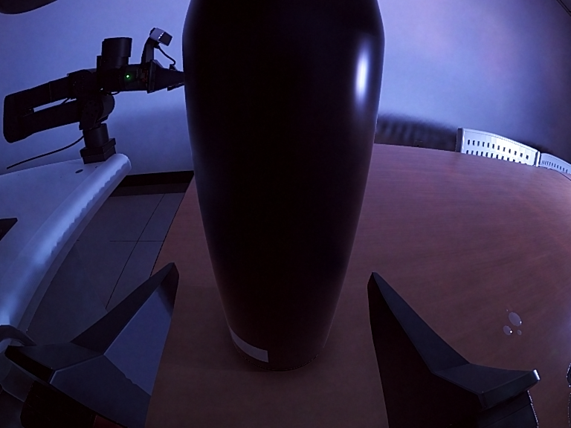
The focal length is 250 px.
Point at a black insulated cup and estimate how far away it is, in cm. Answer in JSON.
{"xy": [309, 88], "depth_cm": 5.1}
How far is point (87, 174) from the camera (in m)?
0.386
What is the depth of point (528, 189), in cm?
40.4
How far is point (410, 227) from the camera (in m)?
0.265
